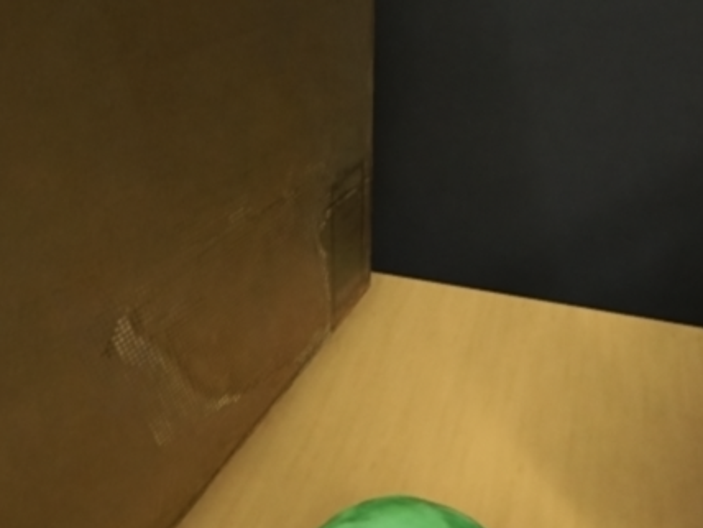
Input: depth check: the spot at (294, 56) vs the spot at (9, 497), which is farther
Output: spot at (294, 56)
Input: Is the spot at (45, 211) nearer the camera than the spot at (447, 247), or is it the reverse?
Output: spot at (45, 211)
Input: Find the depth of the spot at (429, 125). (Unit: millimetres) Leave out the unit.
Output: 418
